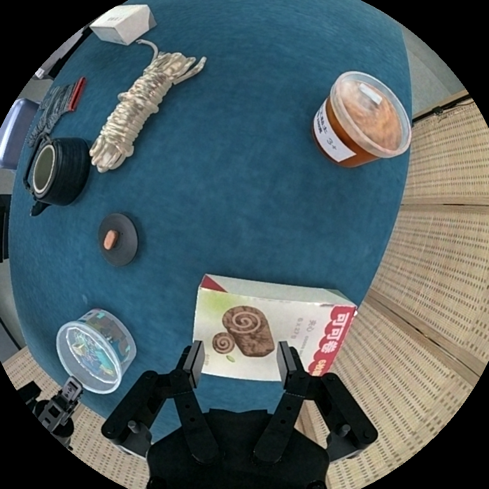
The distance from the gripper fingertips to point (93, 152) is what?
About 0.24 m
Robot, how far forward along the tool axis is point (168, 83) from your fingertips?
About 0.04 m
What move in the plane normal to the approach direction makes the tool tip face point (168, 83) head-on?
Left 0.08 m and up 0.26 m
displacement to point (329, 353), fingertip origin, gripper axes
Right 0.09 m, down 0.03 m and forward 0.02 m
